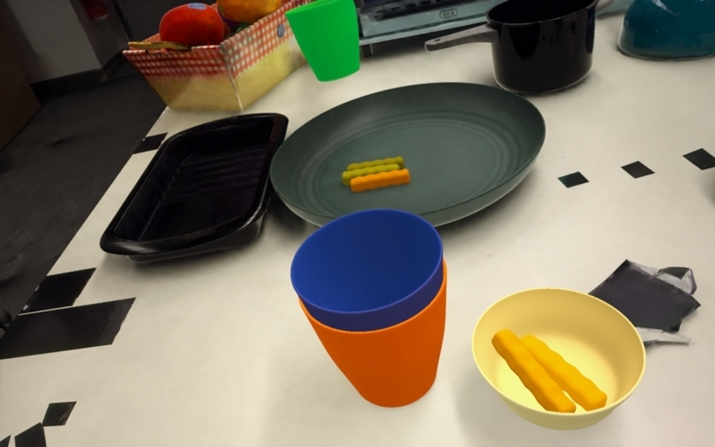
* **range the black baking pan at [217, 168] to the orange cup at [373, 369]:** 38.9 cm
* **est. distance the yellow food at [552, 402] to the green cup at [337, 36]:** 42.9 cm
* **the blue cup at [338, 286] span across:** 7.8 cm
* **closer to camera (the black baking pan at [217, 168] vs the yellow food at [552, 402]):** The yellow food
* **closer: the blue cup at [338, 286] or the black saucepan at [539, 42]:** The blue cup
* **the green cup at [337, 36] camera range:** 55.9 cm
